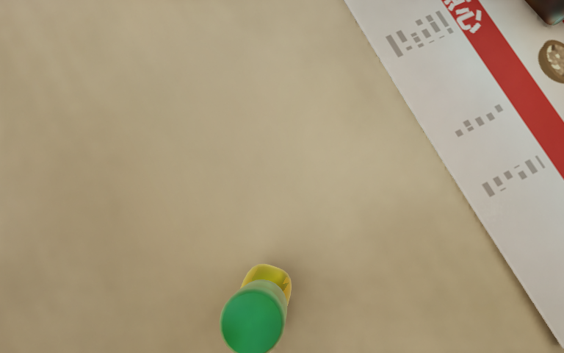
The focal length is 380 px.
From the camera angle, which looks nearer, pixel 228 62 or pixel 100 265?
pixel 100 265

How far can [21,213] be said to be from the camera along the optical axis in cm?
19.3

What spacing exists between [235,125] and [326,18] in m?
0.09

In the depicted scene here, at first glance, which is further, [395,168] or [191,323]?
[395,168]

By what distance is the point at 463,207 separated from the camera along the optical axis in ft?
0.66

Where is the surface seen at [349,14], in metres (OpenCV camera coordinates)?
(0.040, -0.096, 0.226)

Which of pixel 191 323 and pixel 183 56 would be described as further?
pixel 183 56

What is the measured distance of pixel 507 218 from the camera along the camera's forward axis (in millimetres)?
199

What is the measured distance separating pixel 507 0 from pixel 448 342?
20.0 cm

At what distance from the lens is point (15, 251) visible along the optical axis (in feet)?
0.62

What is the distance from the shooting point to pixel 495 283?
0.635 feet

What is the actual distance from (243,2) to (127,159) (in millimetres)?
113

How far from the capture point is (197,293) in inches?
7.37

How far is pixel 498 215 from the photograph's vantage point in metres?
0.20

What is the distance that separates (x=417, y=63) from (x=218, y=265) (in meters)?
0.16

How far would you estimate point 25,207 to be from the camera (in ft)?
0.64

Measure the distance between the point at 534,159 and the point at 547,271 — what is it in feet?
0.20

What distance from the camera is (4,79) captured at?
0.685 feet

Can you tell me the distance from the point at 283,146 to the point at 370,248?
2.76 inches

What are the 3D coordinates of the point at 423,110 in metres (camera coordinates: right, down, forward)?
(0.078, -0.036, 0.212)

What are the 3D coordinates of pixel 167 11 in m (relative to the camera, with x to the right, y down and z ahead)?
(-0.066, -0.096, 0.222)
